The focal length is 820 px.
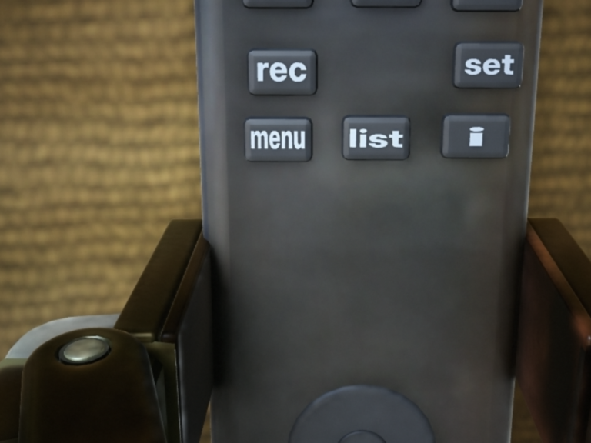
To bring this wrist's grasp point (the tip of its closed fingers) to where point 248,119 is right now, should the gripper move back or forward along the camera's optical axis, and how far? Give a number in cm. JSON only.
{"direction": "back", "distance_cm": 2.1}

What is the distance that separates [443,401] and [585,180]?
69mm

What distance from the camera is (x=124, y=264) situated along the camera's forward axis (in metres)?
0.164

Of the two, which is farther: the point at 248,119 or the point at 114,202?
the point at 114,202

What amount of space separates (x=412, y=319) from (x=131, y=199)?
0.070 metres

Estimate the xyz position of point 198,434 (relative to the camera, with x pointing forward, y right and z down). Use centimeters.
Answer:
(10.4, -1.2, 2.7)

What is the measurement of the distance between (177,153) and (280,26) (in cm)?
6.1

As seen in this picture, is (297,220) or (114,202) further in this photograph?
(114,202)

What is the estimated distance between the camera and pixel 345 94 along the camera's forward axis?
0.344 feet

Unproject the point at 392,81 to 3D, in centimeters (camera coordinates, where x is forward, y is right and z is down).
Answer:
(10.4, 1.2, -1.8)

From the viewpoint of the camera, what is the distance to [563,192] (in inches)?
6.46

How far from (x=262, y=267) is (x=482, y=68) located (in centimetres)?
3.9

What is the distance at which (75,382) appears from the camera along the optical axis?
75mm

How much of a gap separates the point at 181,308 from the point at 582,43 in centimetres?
10.4

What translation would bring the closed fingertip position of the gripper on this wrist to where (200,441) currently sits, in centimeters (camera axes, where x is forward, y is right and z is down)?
(5.1, -3.1, 3.9)

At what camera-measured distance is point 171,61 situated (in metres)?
0.156

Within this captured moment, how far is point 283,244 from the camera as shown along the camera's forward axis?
11.1cm

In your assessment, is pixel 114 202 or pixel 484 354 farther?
pixel 114 202

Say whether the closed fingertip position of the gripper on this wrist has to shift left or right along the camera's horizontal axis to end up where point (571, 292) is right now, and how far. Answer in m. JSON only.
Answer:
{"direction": "right", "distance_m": 0.022}

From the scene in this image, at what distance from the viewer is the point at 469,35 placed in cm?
10.2

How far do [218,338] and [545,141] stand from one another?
0.272 ft

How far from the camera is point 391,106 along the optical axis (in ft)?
0.345

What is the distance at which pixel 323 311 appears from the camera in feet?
0.371

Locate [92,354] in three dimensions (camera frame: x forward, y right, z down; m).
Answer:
(0.079, -0.019, 0.013)

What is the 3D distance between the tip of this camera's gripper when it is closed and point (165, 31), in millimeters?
62
